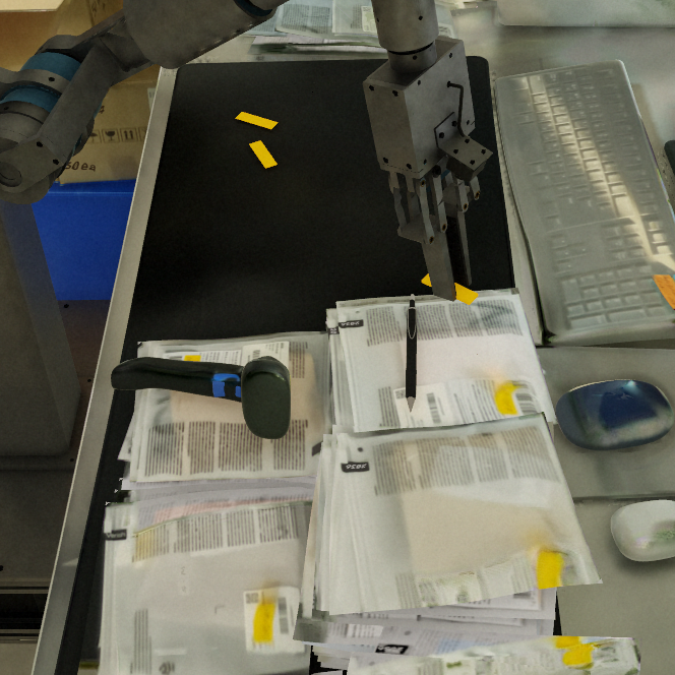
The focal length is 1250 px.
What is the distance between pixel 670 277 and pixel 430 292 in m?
0.236

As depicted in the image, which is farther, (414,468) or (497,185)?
(497,185)

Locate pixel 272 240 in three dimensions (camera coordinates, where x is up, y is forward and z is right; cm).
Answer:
(10.4, 134.0, -6.9)

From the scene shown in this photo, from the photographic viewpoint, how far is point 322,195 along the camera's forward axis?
4.556ft

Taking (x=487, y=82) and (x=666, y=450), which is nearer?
(x=666, y=450)

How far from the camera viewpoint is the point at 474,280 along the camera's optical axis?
1285mm

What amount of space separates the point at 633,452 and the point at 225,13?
0.531m

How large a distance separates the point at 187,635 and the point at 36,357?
2.736 feet

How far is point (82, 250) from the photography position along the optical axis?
7.239ft

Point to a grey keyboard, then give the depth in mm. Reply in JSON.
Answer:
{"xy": [595, 257], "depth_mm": 1272}

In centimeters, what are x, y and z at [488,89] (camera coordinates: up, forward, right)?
(30.0, 151.3, 18.3)

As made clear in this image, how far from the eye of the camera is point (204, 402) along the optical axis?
1111mm

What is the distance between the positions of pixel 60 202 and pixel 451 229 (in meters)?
1.207

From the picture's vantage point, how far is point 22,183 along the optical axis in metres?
0.933

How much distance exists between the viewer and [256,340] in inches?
46.58

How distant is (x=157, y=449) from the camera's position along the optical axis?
1.081 meters

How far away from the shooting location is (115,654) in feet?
3.209
